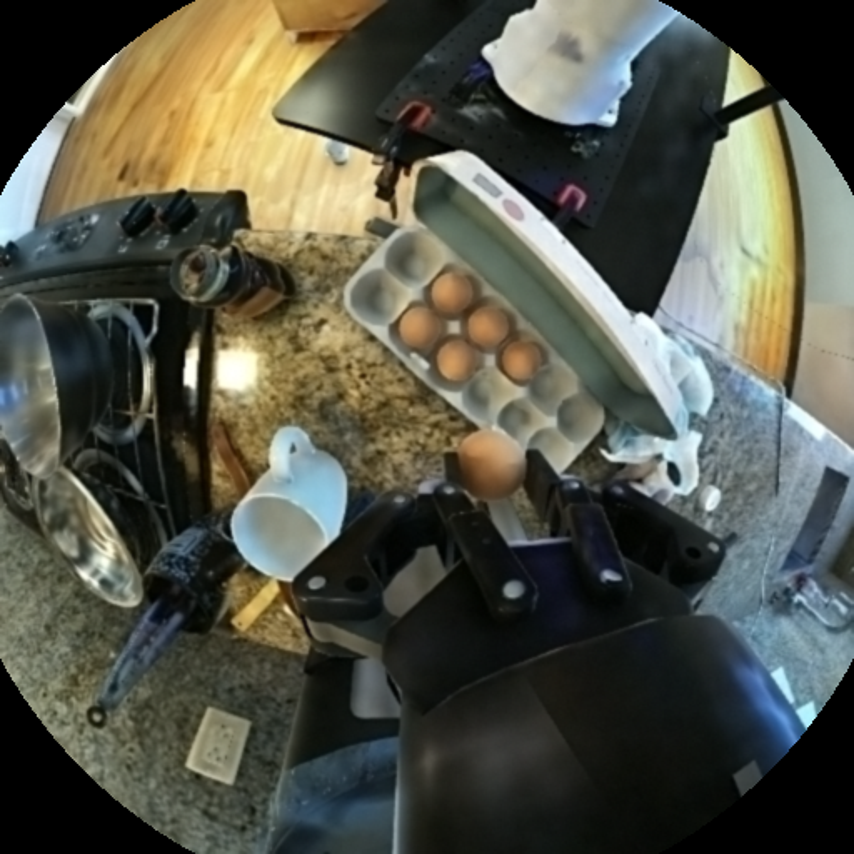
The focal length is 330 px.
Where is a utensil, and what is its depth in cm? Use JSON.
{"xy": [170, 626], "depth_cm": 20.9}
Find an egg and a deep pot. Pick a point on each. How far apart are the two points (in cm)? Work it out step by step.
Egg: pixel (482, 462), depth ~ 15.3 cm
Deep pot: pixel (62, 351), depth ~ 16.5 cm
Gap across the image ~ 36.2 cm
Depth gap = 16.5 - 15.3 = 1.2 cm
Total distance = sqrt(gap across the image**2 + depth gap**2) = sqrt(36.2**2 + 1.2**2) = 36.2 cm
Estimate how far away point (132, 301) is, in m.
0.254
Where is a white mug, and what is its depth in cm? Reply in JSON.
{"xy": [269, 532], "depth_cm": 29.4}
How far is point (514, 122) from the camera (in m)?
0.283
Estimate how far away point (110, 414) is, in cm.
28.8
